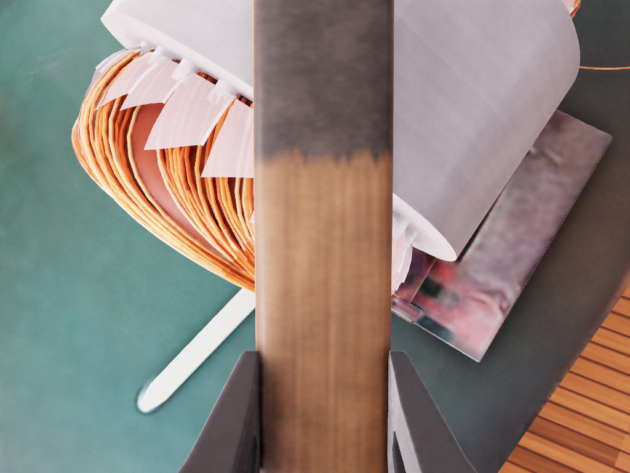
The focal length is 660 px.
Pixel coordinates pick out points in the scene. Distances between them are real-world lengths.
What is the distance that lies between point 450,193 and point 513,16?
2.02 inches

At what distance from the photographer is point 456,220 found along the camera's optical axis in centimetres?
19.8

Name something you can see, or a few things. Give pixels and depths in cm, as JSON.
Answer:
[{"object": "white flat strip", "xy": [170, 380], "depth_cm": 36.6}]

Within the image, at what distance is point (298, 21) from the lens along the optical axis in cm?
12.0

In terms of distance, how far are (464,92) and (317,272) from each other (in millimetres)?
83

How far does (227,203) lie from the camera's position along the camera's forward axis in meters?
0.18

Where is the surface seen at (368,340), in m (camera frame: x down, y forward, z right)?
(0.020, 0.128, 0.010)

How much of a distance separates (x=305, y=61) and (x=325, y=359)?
56mm

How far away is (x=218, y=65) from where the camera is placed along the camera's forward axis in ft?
0.55

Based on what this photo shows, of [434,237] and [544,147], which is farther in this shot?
[544,147]

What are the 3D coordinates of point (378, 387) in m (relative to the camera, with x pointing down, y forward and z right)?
(0.029, 0.129, 0.012)

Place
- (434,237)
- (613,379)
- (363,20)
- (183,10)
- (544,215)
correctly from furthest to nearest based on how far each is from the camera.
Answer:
(613,379) → (544,215) → (434,237) → (183,10) → (363,20)

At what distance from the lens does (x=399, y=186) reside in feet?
0.59

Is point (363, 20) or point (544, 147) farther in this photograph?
point (544, 147)

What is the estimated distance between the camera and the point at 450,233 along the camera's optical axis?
7.84 inches

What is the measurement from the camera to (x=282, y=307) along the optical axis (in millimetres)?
126

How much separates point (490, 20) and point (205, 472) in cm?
14.0

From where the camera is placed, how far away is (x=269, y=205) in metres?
0.12
